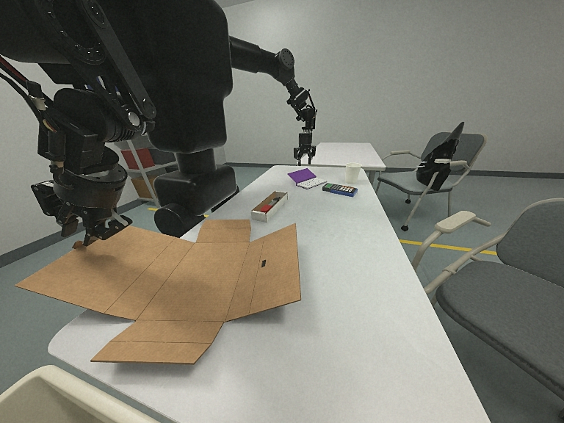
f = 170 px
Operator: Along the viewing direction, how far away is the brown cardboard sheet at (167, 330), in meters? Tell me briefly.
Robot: Approximately 0.261 m.
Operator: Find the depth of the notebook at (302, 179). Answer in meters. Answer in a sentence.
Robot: It's roughly 0.856 m from the lens.
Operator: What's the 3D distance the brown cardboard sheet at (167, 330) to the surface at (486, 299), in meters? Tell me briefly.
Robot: Close to 0.964 m.
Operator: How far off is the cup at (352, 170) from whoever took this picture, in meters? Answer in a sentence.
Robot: That's 0.787 m.
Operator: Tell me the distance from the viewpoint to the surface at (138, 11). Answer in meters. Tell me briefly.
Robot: Around 0.309 m.
